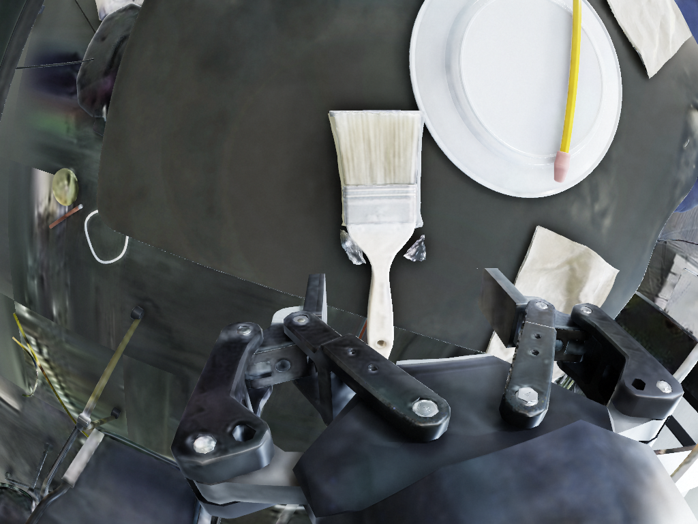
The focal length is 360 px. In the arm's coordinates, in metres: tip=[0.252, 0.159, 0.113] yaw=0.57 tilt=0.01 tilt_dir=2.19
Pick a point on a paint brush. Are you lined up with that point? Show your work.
Paint brush: at (369, 159)
Going straight down, the gripper lands at: (383, 233)
Error right in the picture ≈ -0.009 m
Error up in the picture ≈ 0.051 m
Picture right, in the arm's axes = (cos(yaw), sin(yaw)) = (cos(0.57), sin(0.57)) = (0.842, 0.540)
Picture up, in the arm's axes = (-sin(yaw), cos(yaw)) = (-0.540, 0.842)
Move = error right * picture right + error up * picture up = -0.009 * (0.842, 0.540) + 0.051 * (-0.540, 0.842) = (-0.035, 0.038) m
New position = tip + move = (0.252, 0.159) + (-0.035, 0.038) = (0.217, 0.197) m
Length of the move = sqrt((-0.035)^2 + 0.038^2) = 0.052 m
Lined up (within 0.02 m)? 0.052 >= 0.02, so no
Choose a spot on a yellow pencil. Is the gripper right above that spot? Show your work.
Yellow pencil: at (564, 165)
Going straight down, the gripper lands at: (383, 233)
Error right in the picture ≈ 0.132 m
Error up in the picture ≈ 0.053 m
Picture right, in the arm's axes = (cos(yaw), sin(yaw)) = (cos(0.57), sin(0.57)) = (0.842, 0.540)
Picture up, in the arm's axes = (-sin(yaw), cos(yaw)) = (-0.540, 0.842)
Move = error right * picture right + error up * picture up = 0.132 * (0.842, 0.540) + 0.053 * (-0.540, 0.842) = (0.083, 0.116) m
New position = tip + move = (0.252, 0.159) + (0.083, 0.116) = (0.335, 0.275) m
Length of the move = sqrt(0.083^2 + 0.116^2) = 0.143 m
Lined up (within 0.02 m)? 0.143 >= 0.02, so no
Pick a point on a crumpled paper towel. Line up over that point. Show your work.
Crumpled paper towel: at (648, 22)
Going straight down, the gripper lands at: (383, 233)
Error right in the picture ≈ 0.249 m
Error up in the picture ≈ 0.198 m
Picture right, in the arm's axes = (cos(yaw), sin(yaw)) = (cos(0.57), sin(0.57)) = (0.842, 0.540)
Picture up, in the arm's axes = (-sin(yaw), cos(yaw)) = (-0.540, 0.842)
Move = error right * picture right + error up * picture up = 0.249 * (0.842, 0.540) + 0.198 * (-0.540, 0.842) = (0.103, 0.301) m
New position = tip + move = (0.252, 0.159) + (0.103, 0.301) = (0.355, 0.460) m
Length of the move = sqrt(0.103^2 + 0.301^2) = 0.318 m
Lined up to begin with (within 0.02 m)? 0.318 >= 0.02, so no
